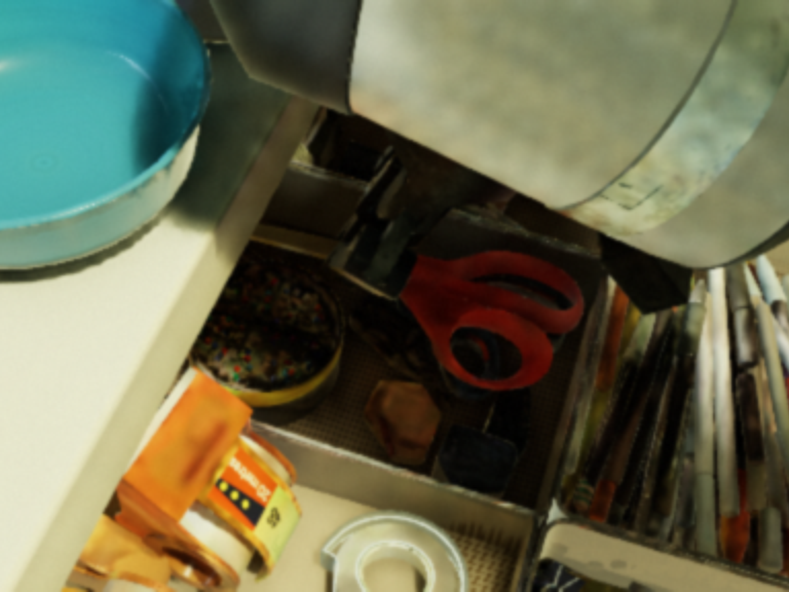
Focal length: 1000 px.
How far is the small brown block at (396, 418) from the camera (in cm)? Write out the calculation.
True span ≈ 3.8 cm
Endpoints: (365, 406), (435, 433)
Span in pixels = sqrt((435 - 365)^2 + (433 - 406)^2) = 75 px
Depth = focal length * true span / span in pixels = 1000 * 3.8 / 75 = 50.7 cm
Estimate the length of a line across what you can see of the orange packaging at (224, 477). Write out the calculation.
True span ≈ 6.9 cm
Endpoints: (166, 558), (256, 434)
Span in pixels = sqrt((256 - 166)^2 + (558 - 434)^2) = 153 px
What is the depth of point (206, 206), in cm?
33.9
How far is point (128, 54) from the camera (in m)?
0.35
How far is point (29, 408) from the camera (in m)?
0.29
